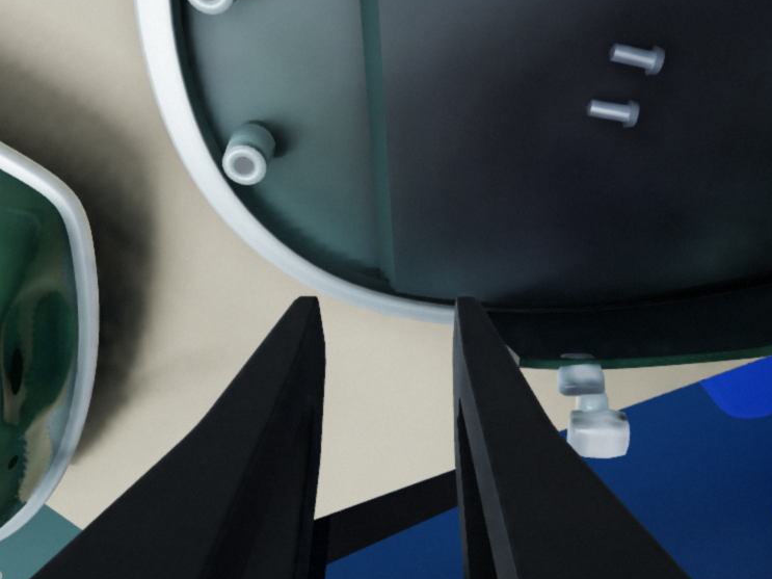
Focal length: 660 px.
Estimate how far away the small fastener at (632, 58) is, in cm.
12.5
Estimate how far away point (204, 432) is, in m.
0.067
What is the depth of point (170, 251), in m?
0.198
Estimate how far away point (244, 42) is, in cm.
13.6
